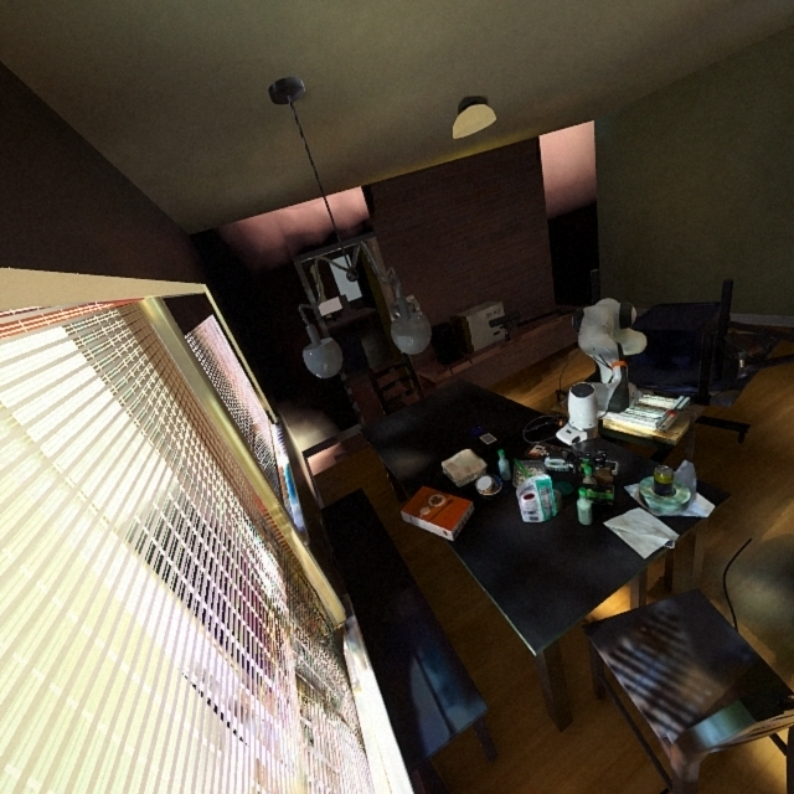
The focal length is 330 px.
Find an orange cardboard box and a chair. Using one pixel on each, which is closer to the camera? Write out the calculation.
Orange cardboard box: at (428, 512), depth ≈ 152.6 cm
Chair: at (696, 700), depth ≈ 100.2 cm
Comparison: 100.2 < 152.6
Closer to the camera: chair
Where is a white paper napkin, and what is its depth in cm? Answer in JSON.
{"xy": [644, 539], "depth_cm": 117.1}
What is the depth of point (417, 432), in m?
2.265
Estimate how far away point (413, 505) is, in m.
1.596
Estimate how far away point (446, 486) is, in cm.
171.8
